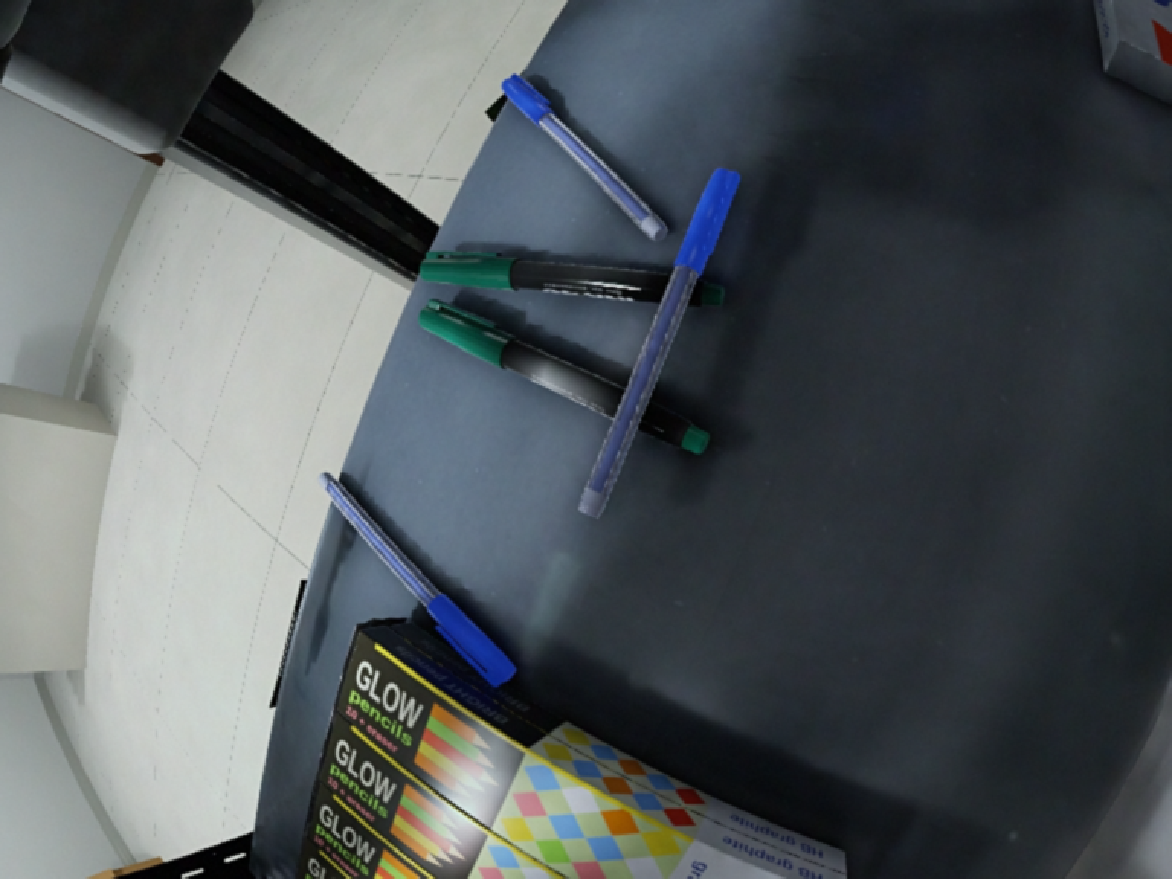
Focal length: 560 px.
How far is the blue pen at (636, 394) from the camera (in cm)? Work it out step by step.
Physical size ~ 9.4 cm
Edge pixels: (587, 515), (689, 267)
Apparent size = sqrt((689 - 587)**2 + (515 - 267)**2) = 268 px
Depth = focal length * physical size / apparent size = 560 * 9.4 / 268 = 19.6 cm
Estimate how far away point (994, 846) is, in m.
0.129
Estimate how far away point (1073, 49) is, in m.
0.149
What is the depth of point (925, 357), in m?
0.171
